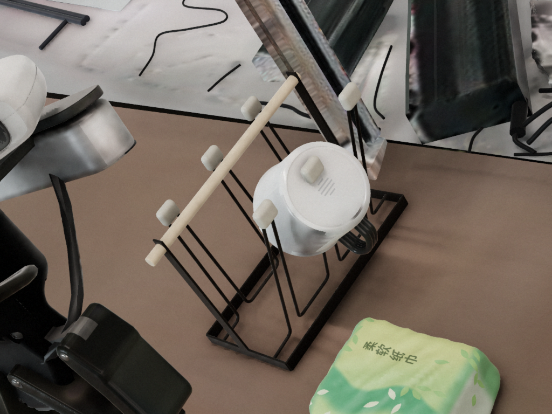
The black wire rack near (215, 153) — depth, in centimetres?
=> The black wire rack near (215, 153) sits about 103.2 cm away.
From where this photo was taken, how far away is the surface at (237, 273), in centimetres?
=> 116.6 cm.
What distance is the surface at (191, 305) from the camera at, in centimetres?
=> Its depth is about 116.5 cm.
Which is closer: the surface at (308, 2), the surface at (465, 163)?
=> It's the surface at (465, 163).
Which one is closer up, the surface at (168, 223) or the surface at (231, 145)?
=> It looks like the surface at (168, 223) is nearer.
